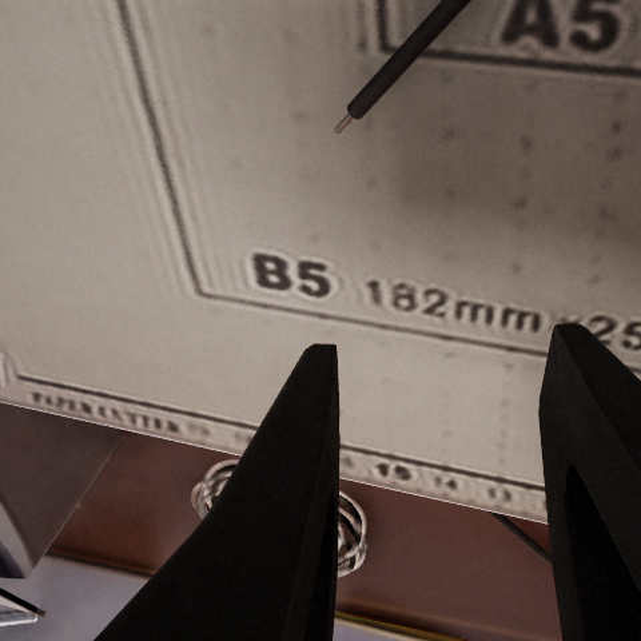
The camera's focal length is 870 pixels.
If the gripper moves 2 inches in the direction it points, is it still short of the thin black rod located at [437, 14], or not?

nope

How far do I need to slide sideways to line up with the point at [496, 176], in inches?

0.3 inches to the right

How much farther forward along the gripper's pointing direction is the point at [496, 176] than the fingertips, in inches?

approx. 1.0 inches

